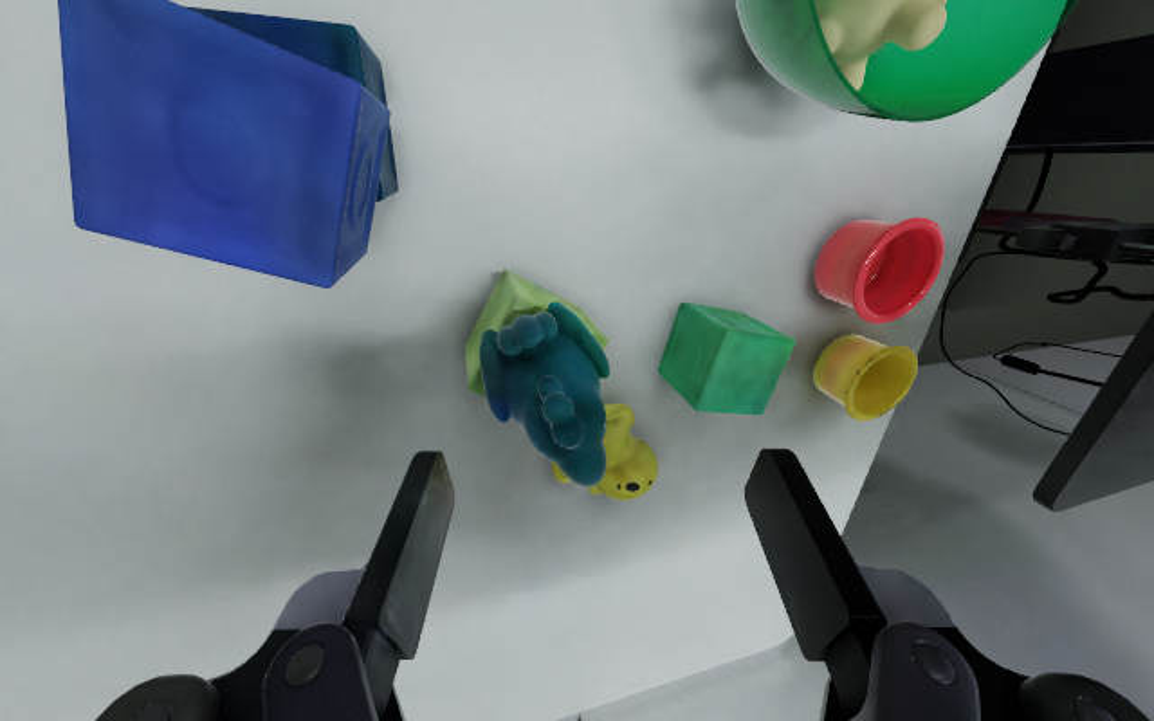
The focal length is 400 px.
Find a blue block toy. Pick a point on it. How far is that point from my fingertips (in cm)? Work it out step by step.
Where the fingertips would meet: pixel (600, 443), depth ~ 11.0 cm
Blue block toy: pixel (229, 166), depth ~ 9.7 cm
Ahead = object depth - fingertip depth = 9.7 - 11.0 = -1.3 cm
Right of the fingertips ~ -9.0 cm
Down from the fingertips ~ -6.9 cm
Distance = sqrt(ahead**2 + right**2 + down**2) = sqrt((-1.3)**2 + (-9.0)**2 + (-6.9)**2) = 11.4 cm
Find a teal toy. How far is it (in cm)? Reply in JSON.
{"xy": [567, 408], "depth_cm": 13.7}
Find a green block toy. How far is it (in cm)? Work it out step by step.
Position in the image: (751, 361)
Opposite edges: (668, 339), (775, 386)
Size in pixels = sqrt((775 - 668)**2 + (386 - 339)**2) = 117 px
Physical size ~ 7.4 cm
Distance = focal length * physical size / size in pixels = 400 * 7.4 / 117 = 25.3 cm
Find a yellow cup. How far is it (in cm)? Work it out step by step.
Position in the image: (879, 381)
Opposite edges: (833, 340), (899, 399)
Size in pixels = sqrt((899 - 833)**2 + (399 - 340)**2) = 89 px
Physical size ~ 6.9 cm
Distance = focal length * physical size / size in pixels = 400 * 6.9 / 89 = 31.0 cm
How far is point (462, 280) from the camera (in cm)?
22.8
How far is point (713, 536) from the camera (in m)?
0.399
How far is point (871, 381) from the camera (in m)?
0.337
